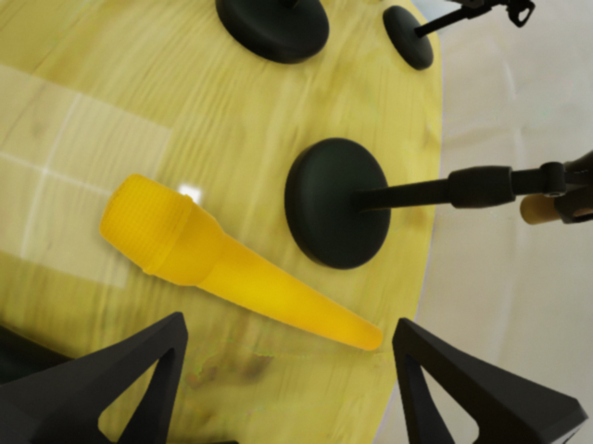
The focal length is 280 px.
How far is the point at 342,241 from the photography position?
8.20 inches

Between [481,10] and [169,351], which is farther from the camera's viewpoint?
[481,10]

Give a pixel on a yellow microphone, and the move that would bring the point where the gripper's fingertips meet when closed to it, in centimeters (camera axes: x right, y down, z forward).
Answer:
[155,239], offset (-6.0, -3.5, 1.1)

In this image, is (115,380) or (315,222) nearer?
(115,380)

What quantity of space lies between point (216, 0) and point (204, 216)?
180 millimetres

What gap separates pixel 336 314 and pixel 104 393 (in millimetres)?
165

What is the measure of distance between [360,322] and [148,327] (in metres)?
0.173

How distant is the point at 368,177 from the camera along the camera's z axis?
228mm

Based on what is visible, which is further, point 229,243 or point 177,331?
point 229,243

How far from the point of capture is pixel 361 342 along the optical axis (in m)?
0.215

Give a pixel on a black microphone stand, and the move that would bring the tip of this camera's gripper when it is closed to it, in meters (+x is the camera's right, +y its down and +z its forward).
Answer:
(411, 35), offset (0.163, -0.303, 0.206)

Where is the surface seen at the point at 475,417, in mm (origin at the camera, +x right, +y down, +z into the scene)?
(43, 47, 46)

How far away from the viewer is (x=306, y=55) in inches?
8.05

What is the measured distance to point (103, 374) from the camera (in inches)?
1.93

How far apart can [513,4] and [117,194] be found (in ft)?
1.493

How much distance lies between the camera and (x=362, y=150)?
0.229 m

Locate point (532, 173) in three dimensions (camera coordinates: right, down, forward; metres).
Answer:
(0.120, -0.025, 0.106)

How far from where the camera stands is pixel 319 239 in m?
0.197

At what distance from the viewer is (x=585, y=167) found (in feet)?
0.286
